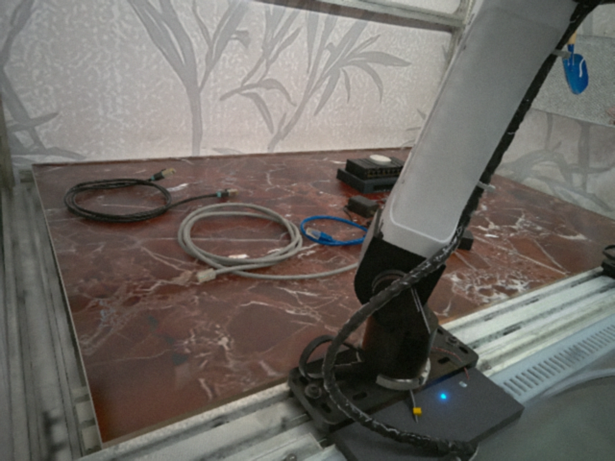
**If I drew a straight line from the surface at (416, 158) to the black power adapter at (358, 207), how long would it be (cm)?**
about 49.6 centimeters

**If I drew a straight line from the black ethernet cable at (122, 218) to the surface at (465, 287), how long would it be (cm)?**
about 52.3 centimeters

**If I drew a straight line from the black network switch at (363, 165) to the surface at (88, 314), how long would it be (cm)?**
about 63.7 centimeters

**If I drew a straight line from the grey ethernet cable at (216, 262) to the surface at (74, 420), how long would it be (cm)?**
about 25.1 centimeters

